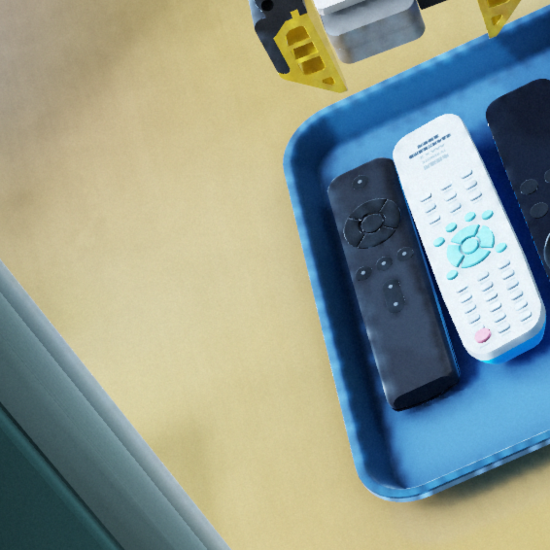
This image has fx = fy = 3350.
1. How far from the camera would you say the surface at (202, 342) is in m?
1.65
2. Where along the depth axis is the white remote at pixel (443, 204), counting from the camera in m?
1.60
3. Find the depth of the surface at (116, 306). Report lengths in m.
1.69
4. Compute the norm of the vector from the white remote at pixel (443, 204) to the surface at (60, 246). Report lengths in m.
0.23
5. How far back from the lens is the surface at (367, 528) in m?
1.53
